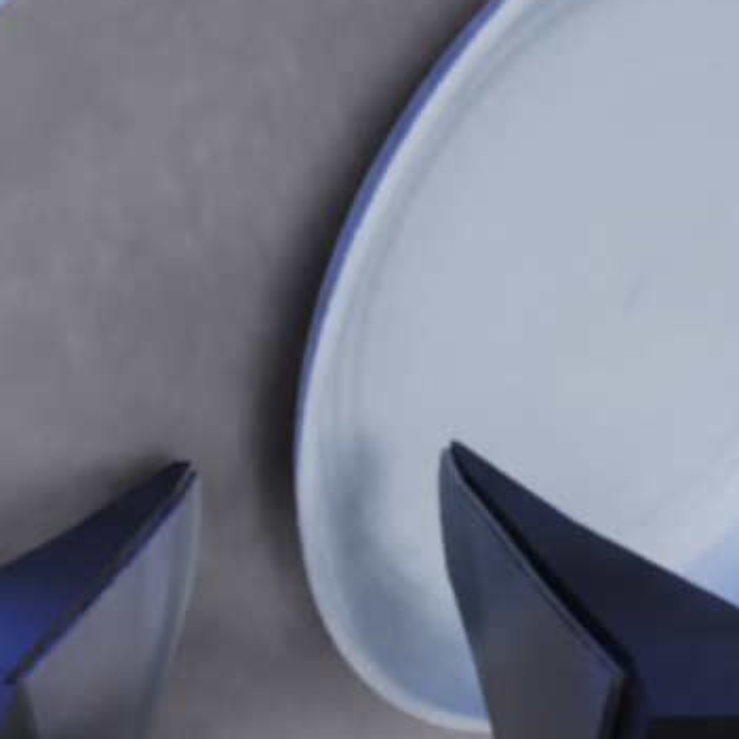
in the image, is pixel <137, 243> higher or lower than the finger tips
higher
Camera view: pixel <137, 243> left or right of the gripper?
left
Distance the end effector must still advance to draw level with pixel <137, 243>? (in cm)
1.1cm
